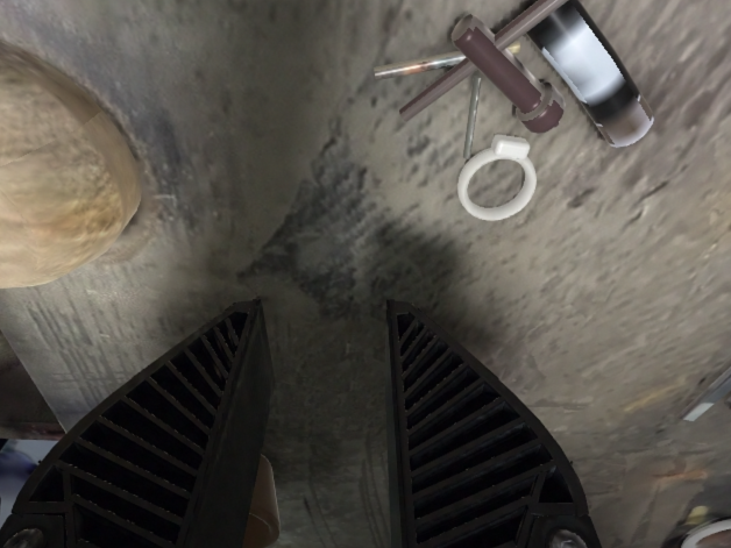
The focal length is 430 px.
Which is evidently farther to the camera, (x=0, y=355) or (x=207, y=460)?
(x=0, y=355)

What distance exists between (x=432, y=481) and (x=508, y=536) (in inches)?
0.45

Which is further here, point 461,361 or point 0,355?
point 0,355

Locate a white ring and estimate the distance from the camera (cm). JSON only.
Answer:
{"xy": [496, 151], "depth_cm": 11.5}

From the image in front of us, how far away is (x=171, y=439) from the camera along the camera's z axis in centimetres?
6.5

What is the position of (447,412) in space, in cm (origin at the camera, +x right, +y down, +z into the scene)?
(1.3, 2.2, 6.8)

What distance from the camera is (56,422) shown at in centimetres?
27.5

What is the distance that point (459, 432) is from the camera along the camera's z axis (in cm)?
6.5

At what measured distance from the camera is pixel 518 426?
0.215ft

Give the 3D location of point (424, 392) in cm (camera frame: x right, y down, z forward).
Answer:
(1.0, 2.0, 7.3)

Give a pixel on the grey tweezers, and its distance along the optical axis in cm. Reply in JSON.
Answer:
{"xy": [695, 406], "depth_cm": 19.1}

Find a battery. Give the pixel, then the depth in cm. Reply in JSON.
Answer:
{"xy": [619, 119], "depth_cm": 10.4}

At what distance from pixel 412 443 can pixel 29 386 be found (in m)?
0.329

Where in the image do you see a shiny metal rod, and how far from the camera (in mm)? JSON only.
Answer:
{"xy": [424, 63], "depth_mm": 104}

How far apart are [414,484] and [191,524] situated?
0.097 feet

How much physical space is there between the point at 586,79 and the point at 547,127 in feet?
0.041

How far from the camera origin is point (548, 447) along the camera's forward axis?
0.204ft

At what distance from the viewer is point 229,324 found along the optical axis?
0.082m

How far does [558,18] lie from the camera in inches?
3.65

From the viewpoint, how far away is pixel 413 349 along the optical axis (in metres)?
0.077

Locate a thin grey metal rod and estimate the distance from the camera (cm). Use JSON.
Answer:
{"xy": [474, 93], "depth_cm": 10.9}

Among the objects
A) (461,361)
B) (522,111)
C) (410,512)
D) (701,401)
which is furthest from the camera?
(701,401)
